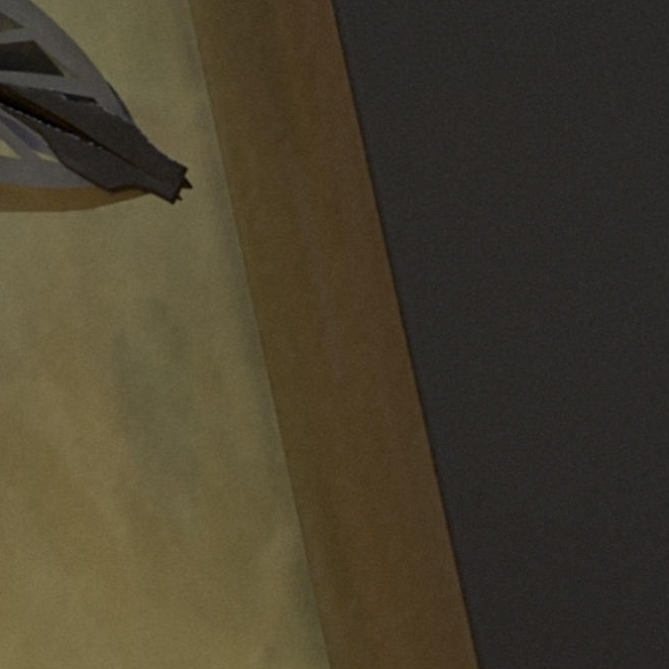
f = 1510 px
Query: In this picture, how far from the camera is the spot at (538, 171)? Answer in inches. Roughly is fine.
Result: 8
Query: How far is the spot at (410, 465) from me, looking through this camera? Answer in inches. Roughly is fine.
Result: 9
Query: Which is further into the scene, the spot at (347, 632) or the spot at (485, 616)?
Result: spot at (347, 632)
